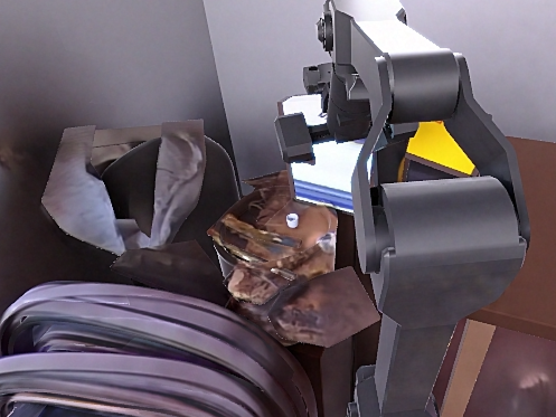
the brown angular slab at pixel (317, 307) depth from viewpoint:
66 cm
point (327, 151) depth from viewpoint:
74 cm
point (471, 228) depth from viewpoint:
18 cm
point (375, 230) depth from viewpoint:
19 cm
